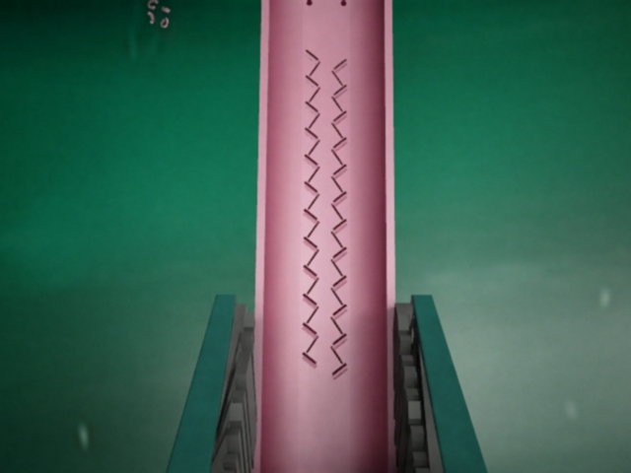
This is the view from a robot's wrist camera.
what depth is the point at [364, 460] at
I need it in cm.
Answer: 14.2
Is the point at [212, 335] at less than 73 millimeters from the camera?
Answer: No.
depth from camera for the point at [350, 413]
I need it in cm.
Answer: 14.5
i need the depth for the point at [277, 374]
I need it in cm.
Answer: 14.4
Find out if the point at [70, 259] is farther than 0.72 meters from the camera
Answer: No.
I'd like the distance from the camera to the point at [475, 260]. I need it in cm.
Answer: 29.6
